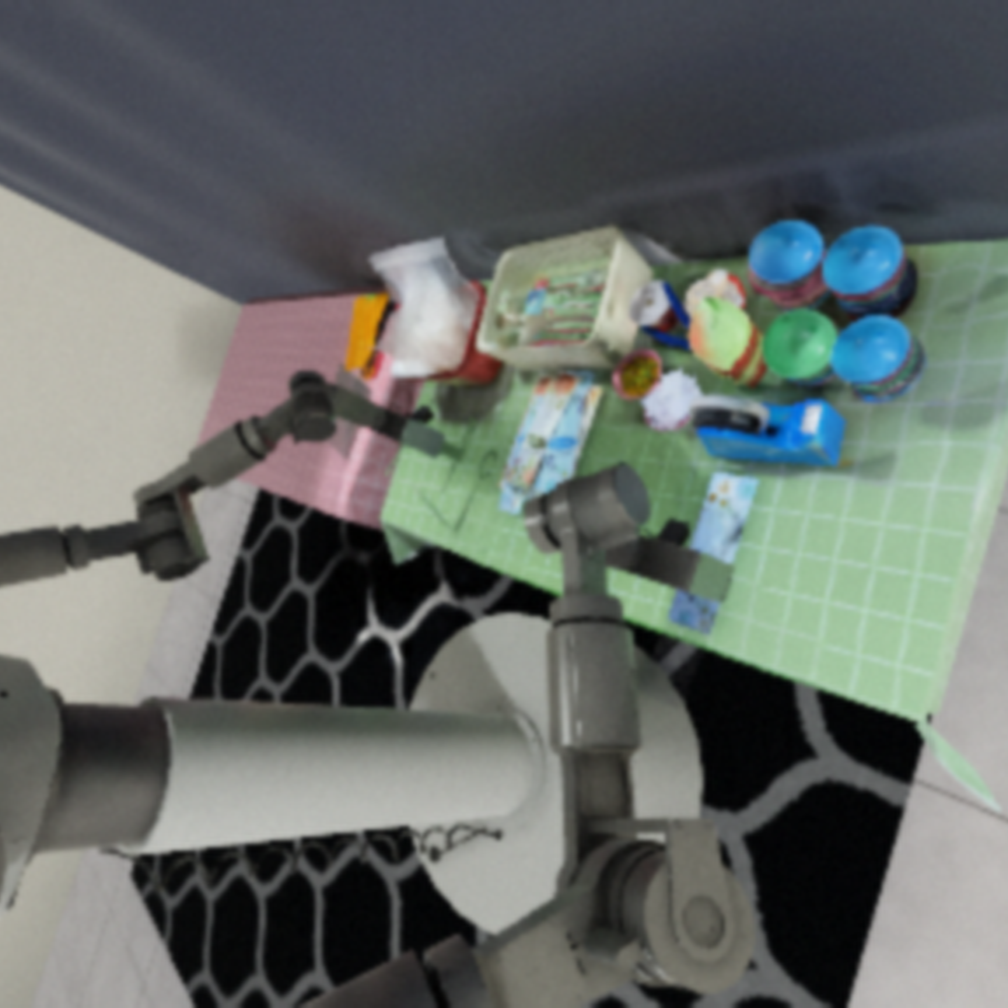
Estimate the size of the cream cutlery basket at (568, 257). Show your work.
Physical size ~ 21.5 cm
Edges: (563, 235), (563, 367)
Size in the image = 367 - 235 = 132 px
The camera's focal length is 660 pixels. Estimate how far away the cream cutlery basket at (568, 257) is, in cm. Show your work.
Depth = focal length * physical size / size in the image = 660 * 21.5 / 132 = 107.5 cm
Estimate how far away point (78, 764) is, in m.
0.621
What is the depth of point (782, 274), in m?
0.799
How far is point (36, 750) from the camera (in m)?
0.548
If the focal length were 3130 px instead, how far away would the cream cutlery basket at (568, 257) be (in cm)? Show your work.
Depth = focal length * physical size / size in the image = 3130 * 21.5 / 132 = 509.8 cm
